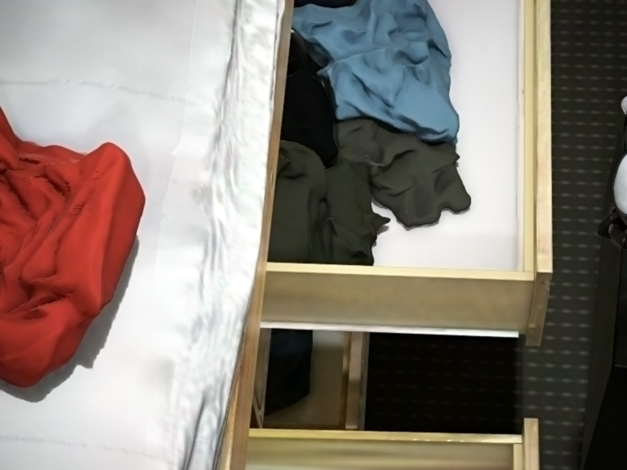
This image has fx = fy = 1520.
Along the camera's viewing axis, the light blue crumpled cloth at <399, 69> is 202 cm out.
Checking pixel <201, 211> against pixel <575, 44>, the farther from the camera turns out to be pixel <575, 44>.
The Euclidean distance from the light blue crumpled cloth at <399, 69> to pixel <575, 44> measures 90 cm.
